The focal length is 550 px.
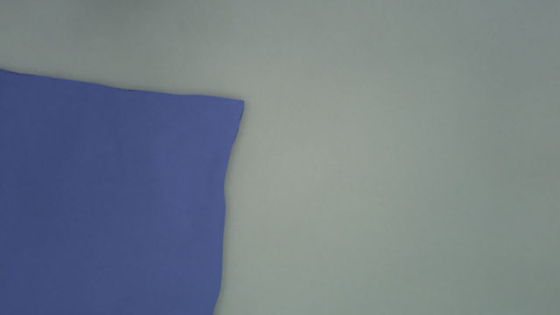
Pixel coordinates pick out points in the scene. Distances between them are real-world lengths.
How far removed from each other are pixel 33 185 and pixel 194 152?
0.649ft

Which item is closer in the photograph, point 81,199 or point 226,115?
point 81,199

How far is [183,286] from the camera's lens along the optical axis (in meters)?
0.678

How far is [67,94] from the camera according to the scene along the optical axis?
2.286ft

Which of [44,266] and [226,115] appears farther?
[226,115]

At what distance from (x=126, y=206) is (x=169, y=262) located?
8.6cm

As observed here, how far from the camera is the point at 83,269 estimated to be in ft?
2.179

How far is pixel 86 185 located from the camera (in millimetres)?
681

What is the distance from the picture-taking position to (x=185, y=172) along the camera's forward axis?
27.79 inches

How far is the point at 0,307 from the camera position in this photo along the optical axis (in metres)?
0.645

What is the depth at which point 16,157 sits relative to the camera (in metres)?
0.673

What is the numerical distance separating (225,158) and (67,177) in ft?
0.637

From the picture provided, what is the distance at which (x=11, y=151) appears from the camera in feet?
2.208

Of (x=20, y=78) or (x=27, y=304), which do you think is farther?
(x=20, y=78)

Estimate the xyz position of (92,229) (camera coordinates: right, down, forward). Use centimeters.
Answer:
(-22.9, 8.8, 67.3)

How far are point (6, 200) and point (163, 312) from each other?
23.1cm

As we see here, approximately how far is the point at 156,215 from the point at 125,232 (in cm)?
4.1

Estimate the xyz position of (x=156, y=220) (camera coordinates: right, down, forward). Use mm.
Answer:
(-154, 78, 687)

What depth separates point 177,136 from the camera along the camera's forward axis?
2.332 ft

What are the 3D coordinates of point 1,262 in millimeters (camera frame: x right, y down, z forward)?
(-329, 124, 653)

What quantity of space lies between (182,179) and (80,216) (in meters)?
0.131
